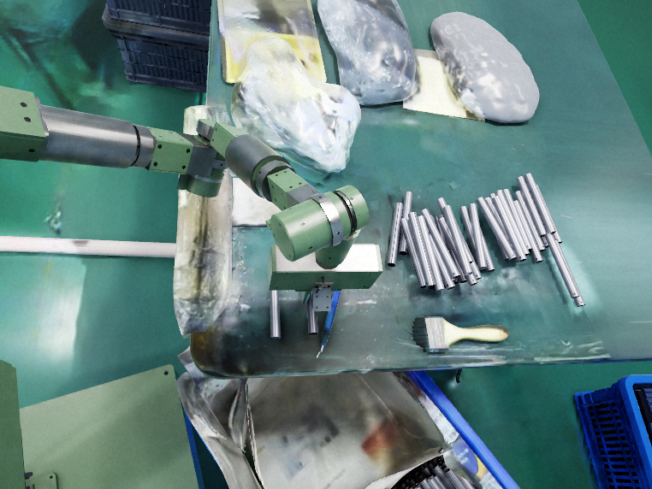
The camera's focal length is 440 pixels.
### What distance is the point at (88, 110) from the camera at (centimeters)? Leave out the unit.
181

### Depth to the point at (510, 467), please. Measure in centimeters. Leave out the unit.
149

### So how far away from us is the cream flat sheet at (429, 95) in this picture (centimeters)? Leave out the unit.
105

